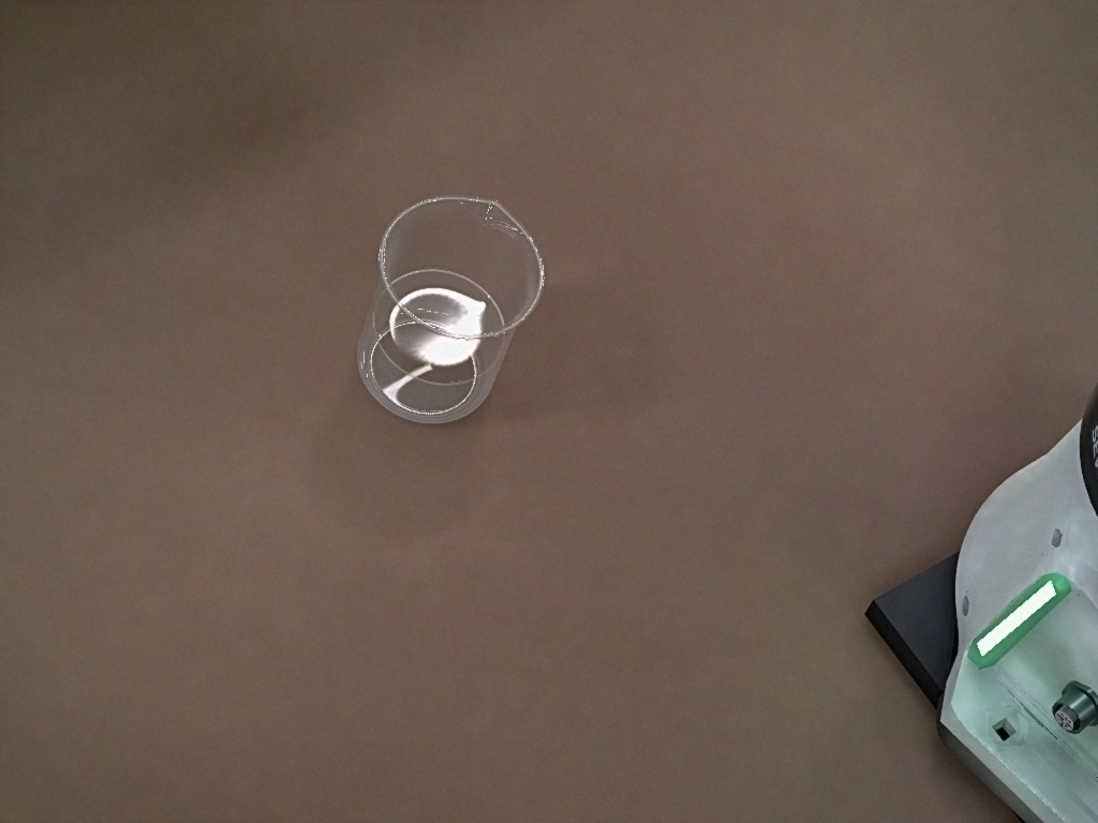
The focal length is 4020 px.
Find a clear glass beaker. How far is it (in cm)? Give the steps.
Position in the image: (448, 277)
Edges: (427, 423), (476, 197)
Apparent size = √((476 - 427)² + (423 - 197)²) = 231 px
Real size ≈ 8.6 cm
Depth = focal length · real size / apparent size = 4020 · 8.6 / 231 = 149.7 cm
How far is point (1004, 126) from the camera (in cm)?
159.7
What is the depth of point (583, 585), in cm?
145.1
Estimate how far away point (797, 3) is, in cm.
160.5
